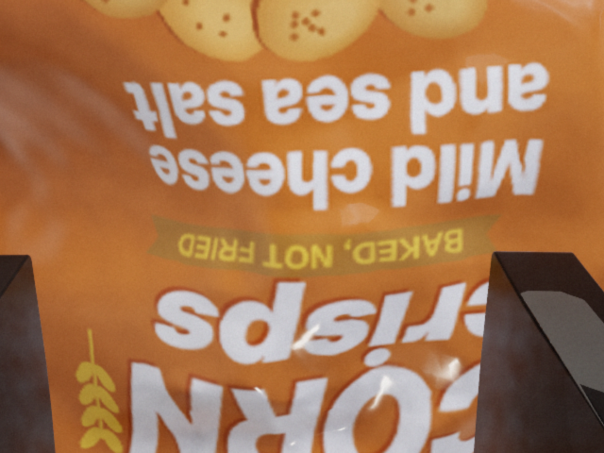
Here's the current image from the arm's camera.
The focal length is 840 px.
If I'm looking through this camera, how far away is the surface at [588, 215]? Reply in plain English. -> I'd say 11.9 cm.
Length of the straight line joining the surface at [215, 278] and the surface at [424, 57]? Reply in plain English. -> It comes to 4.2 cm.
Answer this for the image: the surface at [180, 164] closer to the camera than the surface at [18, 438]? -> No.
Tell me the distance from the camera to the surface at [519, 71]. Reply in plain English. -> Somewhere near 11.0 cm.
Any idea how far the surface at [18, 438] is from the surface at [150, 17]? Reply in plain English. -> Somewhere around 6.2 cm.
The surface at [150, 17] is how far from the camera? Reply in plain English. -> Around 10.9 cm.
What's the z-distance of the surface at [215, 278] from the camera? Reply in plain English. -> I'd say 11.8 cm.
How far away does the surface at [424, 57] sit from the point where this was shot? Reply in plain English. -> I'd estimate 10.9 cm.
